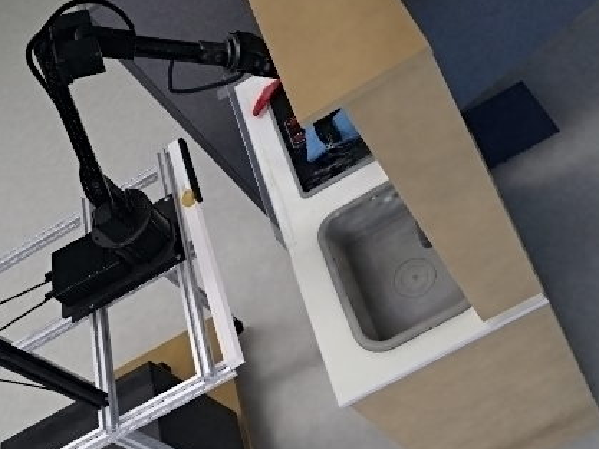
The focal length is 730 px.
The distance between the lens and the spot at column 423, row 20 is 153 cm.
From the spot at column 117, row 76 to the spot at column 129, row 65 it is 130 cm.
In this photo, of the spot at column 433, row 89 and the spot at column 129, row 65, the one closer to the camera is the spot at column 433, row 89.
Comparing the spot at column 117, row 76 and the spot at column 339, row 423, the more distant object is the spot at column 117, row 76.
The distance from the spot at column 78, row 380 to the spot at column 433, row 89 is 66 cm.
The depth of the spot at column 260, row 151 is 121 cm.
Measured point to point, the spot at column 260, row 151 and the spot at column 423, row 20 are 56 cm apart.
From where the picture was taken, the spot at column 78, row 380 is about 99 cm away.
